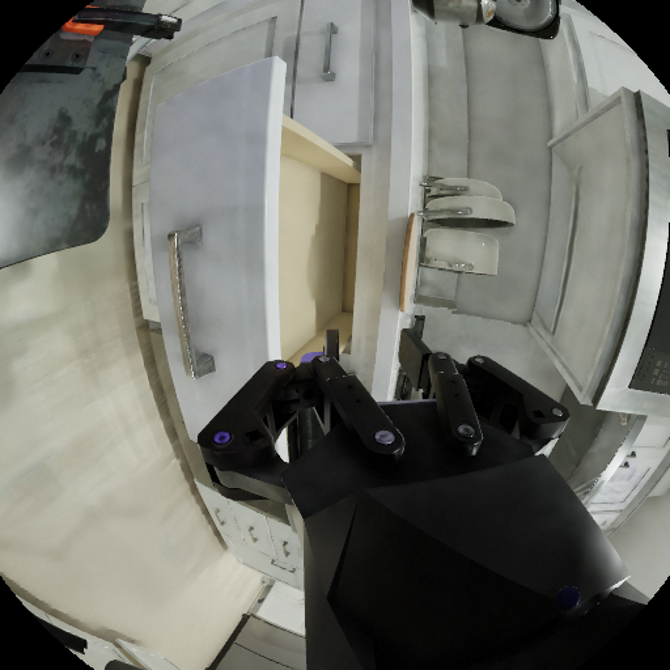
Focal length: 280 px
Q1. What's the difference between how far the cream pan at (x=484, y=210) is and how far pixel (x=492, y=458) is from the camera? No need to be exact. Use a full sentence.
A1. In this image, the cream pan at (x=484, y=210) is behind pixel (x=492, y=458) by roughly 57 centimeters.

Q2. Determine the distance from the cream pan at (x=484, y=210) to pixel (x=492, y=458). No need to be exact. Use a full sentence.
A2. Going straight from the cream pan at (x=484, y=210) to pixel (x=492, y=458) covers 77 centimeters.

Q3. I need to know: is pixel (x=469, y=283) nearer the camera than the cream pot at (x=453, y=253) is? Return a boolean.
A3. false

